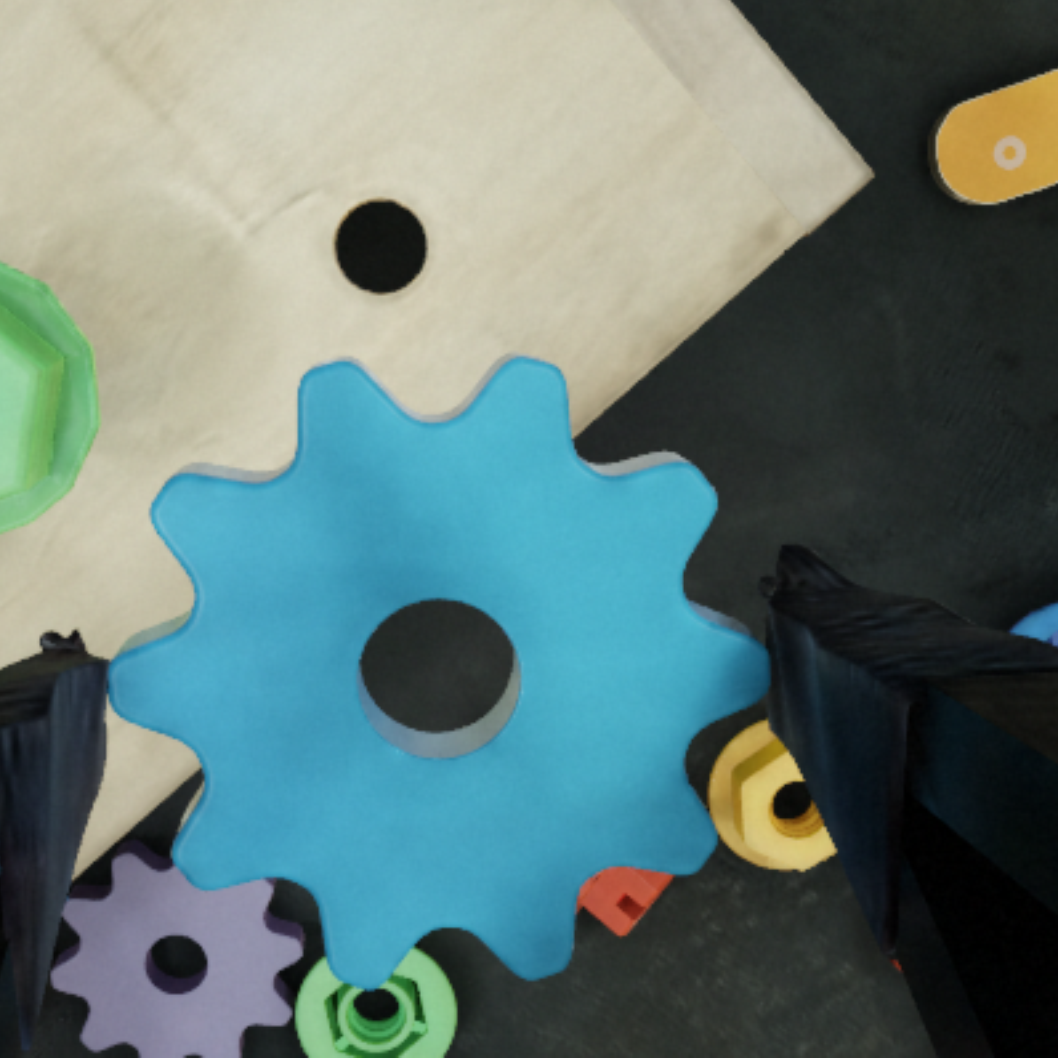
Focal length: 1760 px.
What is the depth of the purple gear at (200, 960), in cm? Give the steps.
True size ≈ 4.3 cm
Opposite edges: (79, 939), (278, 975)
Size in pixels = √((278 - 79)² + (975 - 939)²) = 202 px
Distance = focal length · true size / size in pixels = 1760 · 4.3 / 202 = 37.5 cm
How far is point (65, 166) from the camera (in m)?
0.23
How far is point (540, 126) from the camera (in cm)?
23.5
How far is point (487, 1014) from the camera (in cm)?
38.9
